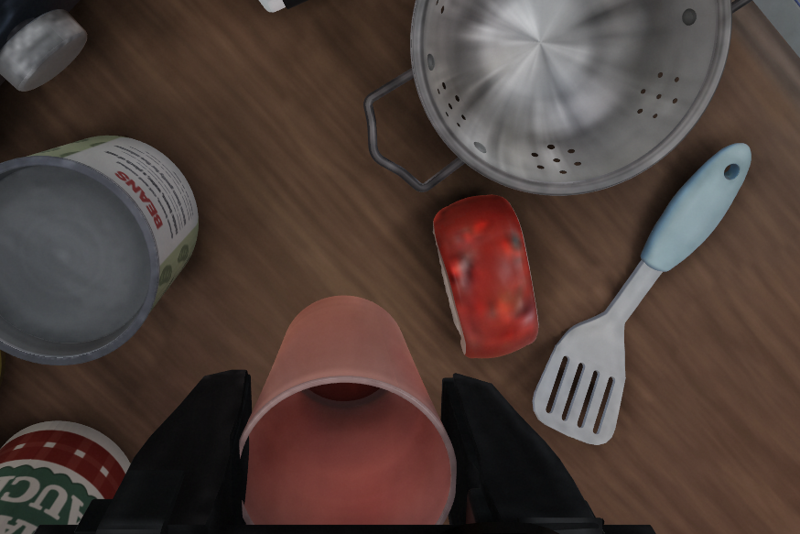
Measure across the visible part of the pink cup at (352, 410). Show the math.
True span ≈ 3.3 cm
Edges: (253, 410), (435, 410)
Apparent span = 435 - 253 = 182 px
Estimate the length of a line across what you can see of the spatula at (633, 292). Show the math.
True span ≈ 10.9 cm
Edges: (561, 433), (697, 169)
Apparent span = sqrt((697 - 561)^2 + (433 - 169)^2) = 297 px
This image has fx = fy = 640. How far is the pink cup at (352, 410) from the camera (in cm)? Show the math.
Depth = focal length * true span / apparent span = 640 * 3.3 / 182 = 11.6 cm
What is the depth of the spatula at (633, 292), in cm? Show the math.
Depth = focal length * true span / apparent span = 640 * 10.9 / 297 = 23.5 cm
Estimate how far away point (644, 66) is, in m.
0.216
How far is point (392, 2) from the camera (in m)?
0.228
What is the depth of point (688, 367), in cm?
25.6
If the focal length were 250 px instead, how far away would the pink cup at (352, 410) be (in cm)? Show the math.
Depth = focal length * true span / apparent span = 250 * 3.3 / 182 = 4.5 cm
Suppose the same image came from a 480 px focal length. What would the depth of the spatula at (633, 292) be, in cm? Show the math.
Depth = focal length * true span / apparent span = 480 * 10.9 / 297 = 17.6 cm
